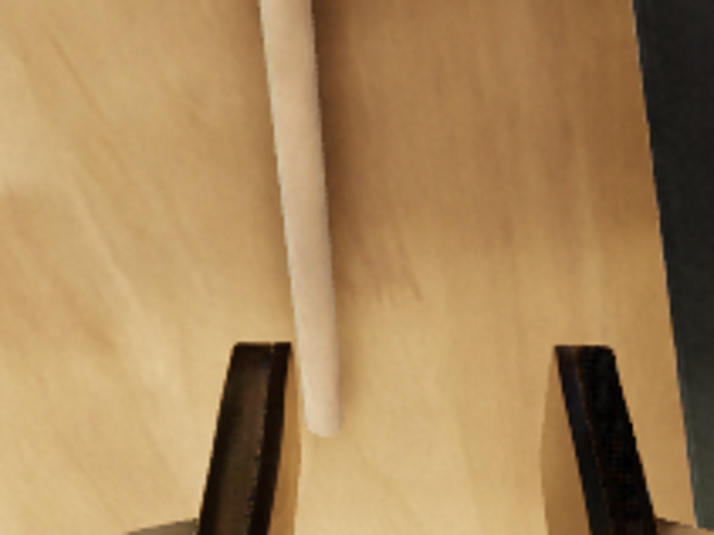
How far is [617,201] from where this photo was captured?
0.938 ft

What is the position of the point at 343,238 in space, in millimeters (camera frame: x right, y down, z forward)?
(-3, -7, 297)

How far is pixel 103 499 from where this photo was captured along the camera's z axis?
365mm

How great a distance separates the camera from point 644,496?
11.9 centimetres

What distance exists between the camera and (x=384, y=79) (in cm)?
26.9

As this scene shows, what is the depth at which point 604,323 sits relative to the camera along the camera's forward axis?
31.0 cm

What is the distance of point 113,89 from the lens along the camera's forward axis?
0.274 m

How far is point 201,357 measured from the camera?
32.5 centimetres

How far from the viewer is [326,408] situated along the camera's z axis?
0.319m

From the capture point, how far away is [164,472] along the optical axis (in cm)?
35.6

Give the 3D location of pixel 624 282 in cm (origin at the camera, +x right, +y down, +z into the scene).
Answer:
(6.9, 0.4, 30.1)

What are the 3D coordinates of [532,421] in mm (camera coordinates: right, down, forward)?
(50, 44, 334)
